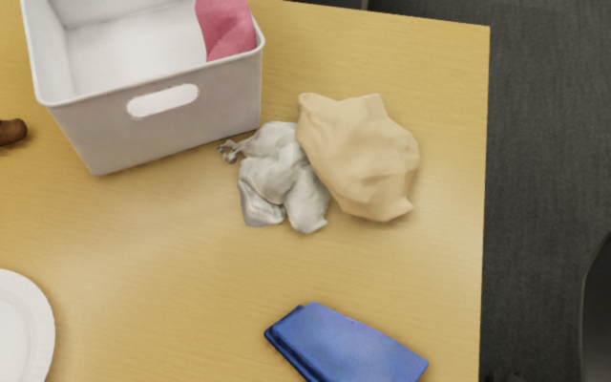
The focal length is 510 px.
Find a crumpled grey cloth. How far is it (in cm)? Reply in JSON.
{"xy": [273, 148], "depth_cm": 71.5}
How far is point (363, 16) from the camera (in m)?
0.923
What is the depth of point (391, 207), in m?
0.671
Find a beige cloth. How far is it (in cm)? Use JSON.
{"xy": [377, 155], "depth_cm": 67.0}
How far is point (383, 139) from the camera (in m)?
0.681
